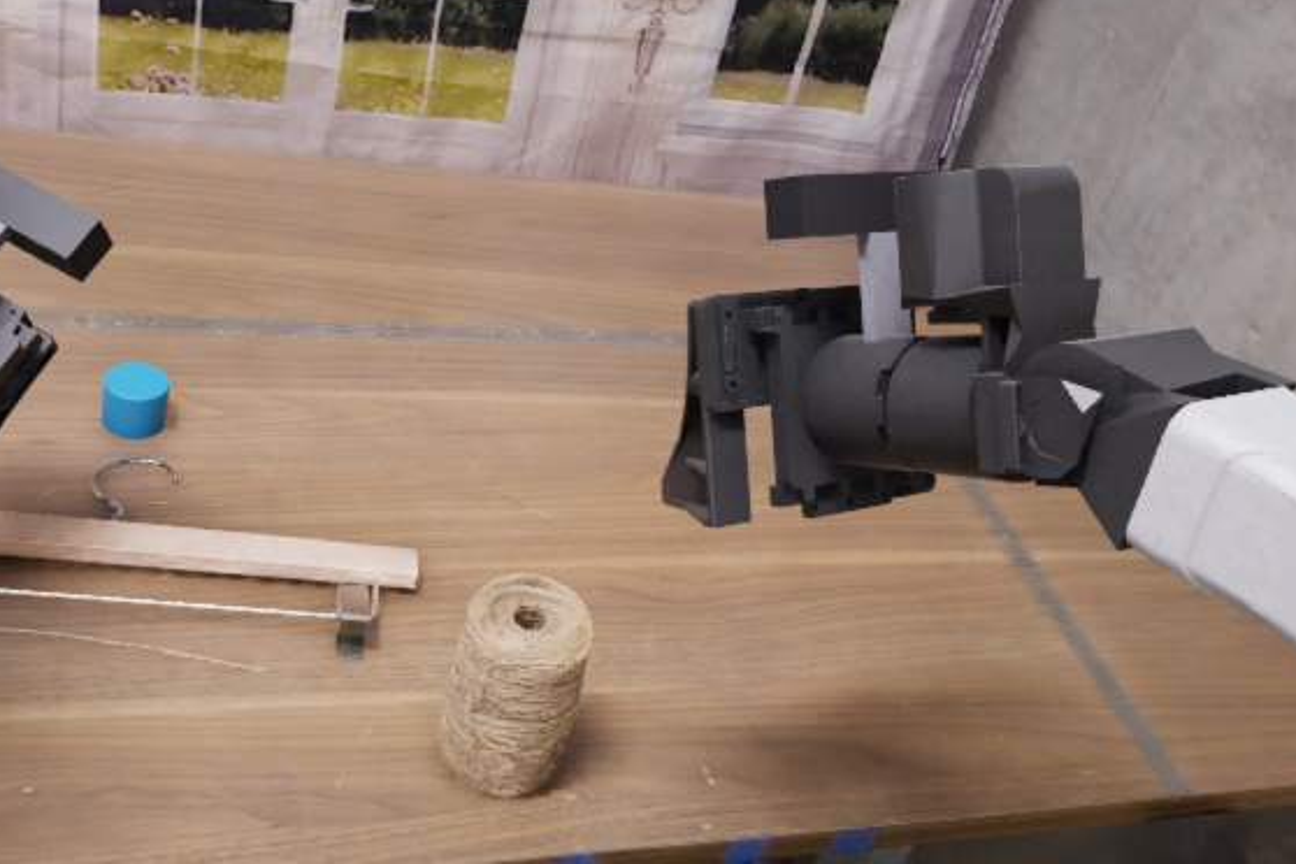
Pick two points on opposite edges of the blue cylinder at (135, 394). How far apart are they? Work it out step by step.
Physical span ≈ 5.0 cm
Edges: (135, 362), (135, 438)
Span in pixels = 438 − 362 = 76 px
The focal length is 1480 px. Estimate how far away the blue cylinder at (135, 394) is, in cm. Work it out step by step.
Depth = focal length × physical span ÷ span in pixels = 1480 × 5.0 ÷ 76 = 97.4 cm
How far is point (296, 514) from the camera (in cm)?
93.6
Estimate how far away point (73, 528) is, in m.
0.855
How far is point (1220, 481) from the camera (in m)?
0.463
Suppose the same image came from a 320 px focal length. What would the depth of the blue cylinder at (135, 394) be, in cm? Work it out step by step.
Depth = focal length × physical span ÷ span in pixels = 320 × 5.0 ÷ 76 = 21.1 cm
